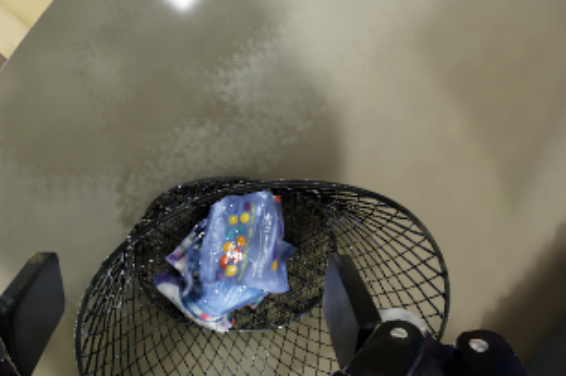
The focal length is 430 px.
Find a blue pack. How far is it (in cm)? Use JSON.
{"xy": [240, 249], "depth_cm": 27.0}
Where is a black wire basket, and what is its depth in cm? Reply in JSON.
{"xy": [242, 187], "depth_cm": 17.5}
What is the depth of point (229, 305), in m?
0.281
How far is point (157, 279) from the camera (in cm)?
30.3
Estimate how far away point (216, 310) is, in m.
0.280
